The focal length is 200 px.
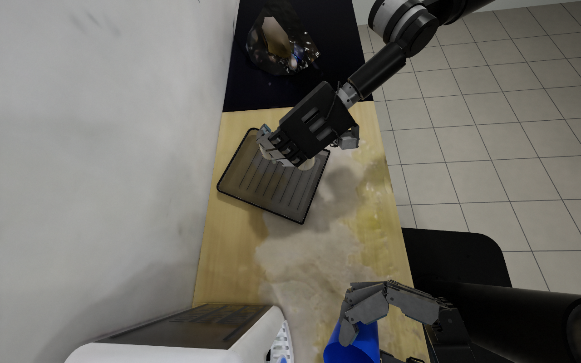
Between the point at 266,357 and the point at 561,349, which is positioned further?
the point at 266,357

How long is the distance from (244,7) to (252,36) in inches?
16.14

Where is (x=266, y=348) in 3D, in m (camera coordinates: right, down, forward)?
(-0.039, 0.271, 0.330)

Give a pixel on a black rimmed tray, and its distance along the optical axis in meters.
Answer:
(279, 196), 0.667 meters

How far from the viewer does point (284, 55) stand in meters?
0.842

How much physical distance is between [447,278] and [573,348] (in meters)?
0.559

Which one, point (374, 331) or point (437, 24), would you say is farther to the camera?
point (437, 24)

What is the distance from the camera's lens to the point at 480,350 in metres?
0.732

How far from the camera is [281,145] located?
41.8 cm

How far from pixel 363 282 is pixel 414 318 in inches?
3.69

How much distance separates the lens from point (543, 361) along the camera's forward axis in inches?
14.14

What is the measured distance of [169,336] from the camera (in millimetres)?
302

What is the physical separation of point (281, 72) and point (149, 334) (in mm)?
926

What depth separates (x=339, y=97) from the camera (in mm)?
383

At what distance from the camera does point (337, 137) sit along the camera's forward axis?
1.392 ft

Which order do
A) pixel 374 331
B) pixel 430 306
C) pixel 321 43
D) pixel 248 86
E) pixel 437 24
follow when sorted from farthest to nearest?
pixel 321 43 → pixel 248 86 → pixel 437 24 → pixel 374 331 → pixel 430 306

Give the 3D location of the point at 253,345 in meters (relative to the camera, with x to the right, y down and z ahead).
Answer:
(-0.054, 0.240, 0.298)

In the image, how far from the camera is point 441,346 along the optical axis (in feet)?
0.724
